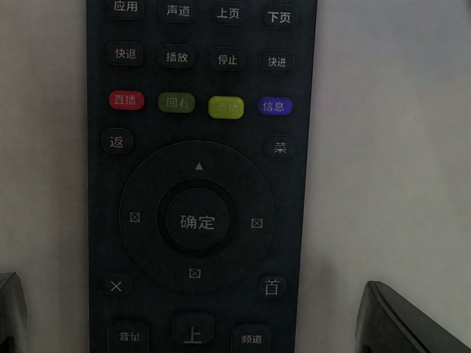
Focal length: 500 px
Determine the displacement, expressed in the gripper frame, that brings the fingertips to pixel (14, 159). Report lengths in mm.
Left: 42 mm, up: 17 mm and forward: 31 mm.
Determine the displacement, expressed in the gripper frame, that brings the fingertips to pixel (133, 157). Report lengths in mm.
Left: 11 mm, up: 25 mm and forward: 16 mm.
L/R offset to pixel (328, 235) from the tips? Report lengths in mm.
Right: 33 mm.
